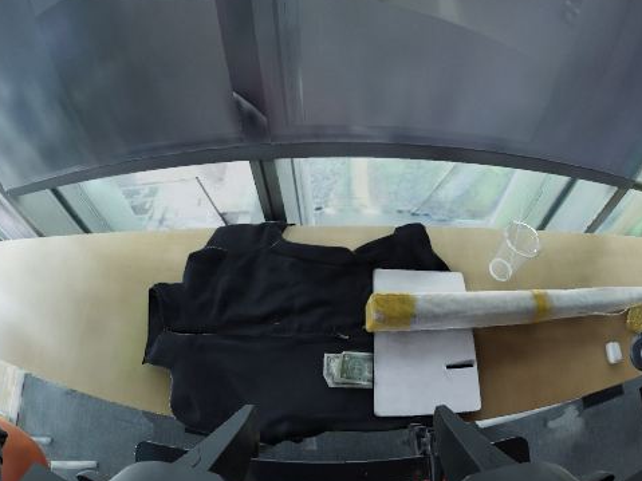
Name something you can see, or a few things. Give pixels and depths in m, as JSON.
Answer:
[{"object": "green banknotes", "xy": [351, 375], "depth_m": 0.493}, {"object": "black garment", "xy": [259, 336], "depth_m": 0.557}, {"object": "white board", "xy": [409, 370], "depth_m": 0.496}, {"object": "clear plastic cup", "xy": [497, 265], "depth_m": 0.596}, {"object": "long roll", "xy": [473, 311], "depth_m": 0.500}]

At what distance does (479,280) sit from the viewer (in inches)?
24.60

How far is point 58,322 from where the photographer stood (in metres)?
0.608

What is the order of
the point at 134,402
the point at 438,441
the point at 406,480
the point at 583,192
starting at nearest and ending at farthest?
the point at 438,441, the point at 406,480, the point at 134,402, the point at 583,192

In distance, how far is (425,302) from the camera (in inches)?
20.29

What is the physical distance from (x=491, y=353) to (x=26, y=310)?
1.279 meters

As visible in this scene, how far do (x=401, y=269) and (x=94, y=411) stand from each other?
156.5cm

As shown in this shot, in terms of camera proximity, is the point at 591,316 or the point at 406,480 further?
the point at 591,316

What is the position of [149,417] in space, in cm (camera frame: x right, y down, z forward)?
(-78.5, 76.5, 106.3)

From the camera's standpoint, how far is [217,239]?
2.323 feet

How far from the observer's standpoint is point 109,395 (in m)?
0.499

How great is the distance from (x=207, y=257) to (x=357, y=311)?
34.0 centimetres

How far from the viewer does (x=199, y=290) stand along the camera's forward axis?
602mm

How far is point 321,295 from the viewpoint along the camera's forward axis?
1.955 ft

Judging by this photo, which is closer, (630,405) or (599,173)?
(599,173)

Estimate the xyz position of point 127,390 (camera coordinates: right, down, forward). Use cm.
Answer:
(-41.9, 30.7, 51.0)

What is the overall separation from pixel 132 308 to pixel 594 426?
1904 millimetres

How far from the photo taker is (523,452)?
29.9 cm
